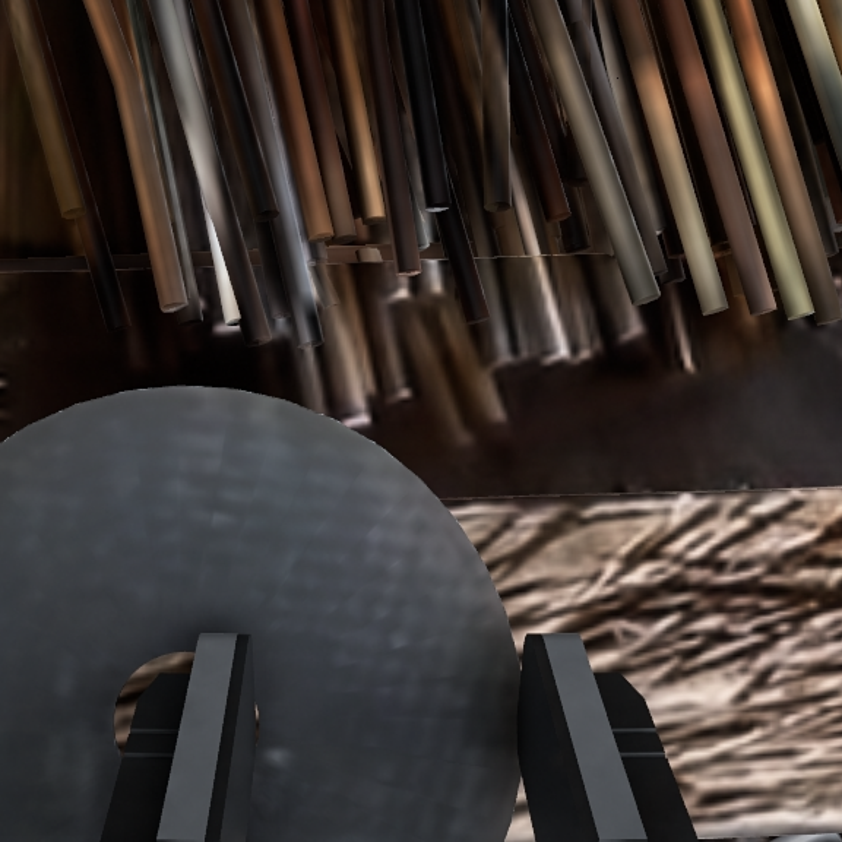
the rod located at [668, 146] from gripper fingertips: 155 millimeters
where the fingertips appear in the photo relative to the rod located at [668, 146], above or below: below
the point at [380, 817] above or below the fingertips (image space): below
